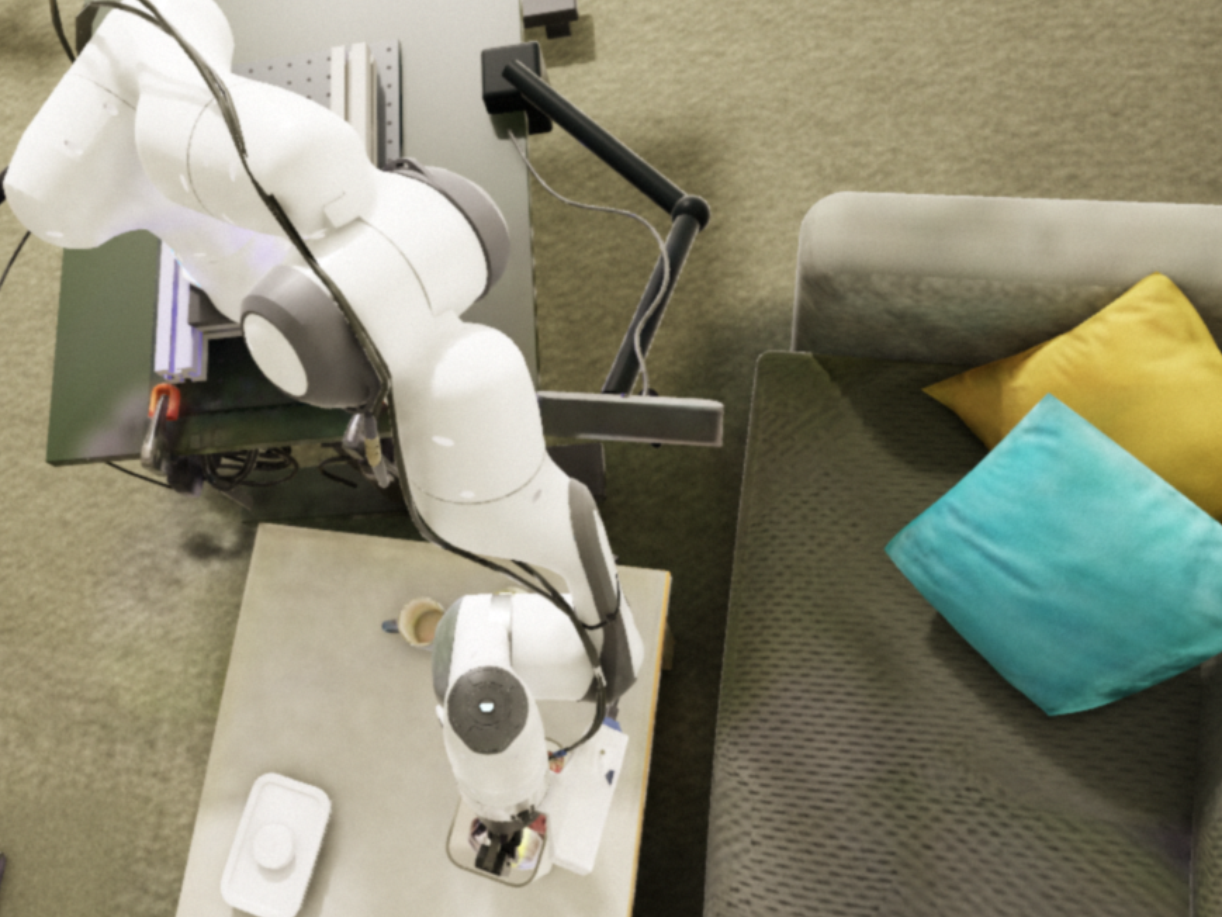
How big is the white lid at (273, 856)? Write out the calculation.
True span ≈ 15.9 cm
Opposite edges: (254, 914), (298, 782)
Apparent span = √((298 - 254)² + (914 - 782)²) = 139 px
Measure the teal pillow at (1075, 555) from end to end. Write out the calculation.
True span ≈ 29.7 cm
Opposite edges: (981, 461), (1189, 669)
Apparent span = √((1189 - 981)² + (669 - 461)²) = 294 px
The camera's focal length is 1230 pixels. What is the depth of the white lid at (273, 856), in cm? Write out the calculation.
Distance = focal length × true span / apparent span = 1230 × 15.9 / 139 = 140.7 cm
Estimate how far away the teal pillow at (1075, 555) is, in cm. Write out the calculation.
Distance = focal length × true span / apparent span = 1230 × 29.7 / 294 = 124.3 cm
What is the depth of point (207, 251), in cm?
121.4
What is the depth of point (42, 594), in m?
2.220
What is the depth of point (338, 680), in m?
1.583
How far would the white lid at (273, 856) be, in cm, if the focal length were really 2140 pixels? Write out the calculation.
Distance = focal length × true span / apparent span = 2140 × 15.9 / 139 = 244.8 cm
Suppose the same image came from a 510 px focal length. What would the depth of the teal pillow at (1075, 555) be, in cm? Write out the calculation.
Distance = focal length × true span / apparent span = 510 × 29.7 / 294 = 51.5 cm
